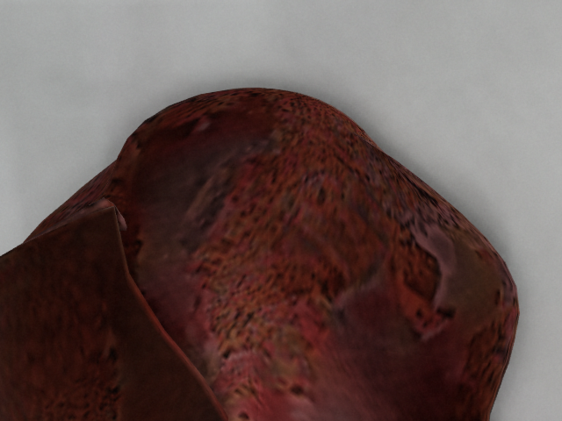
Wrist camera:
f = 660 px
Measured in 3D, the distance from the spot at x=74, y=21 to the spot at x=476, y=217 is 16.1 cm.
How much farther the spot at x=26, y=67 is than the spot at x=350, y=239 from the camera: 4.0 cm.
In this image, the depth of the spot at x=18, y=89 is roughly 24.4 cm.
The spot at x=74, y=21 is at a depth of 24.5 cm.
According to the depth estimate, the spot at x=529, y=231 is 21.5 cm from the camera.
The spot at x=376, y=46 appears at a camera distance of 22.9 cm.
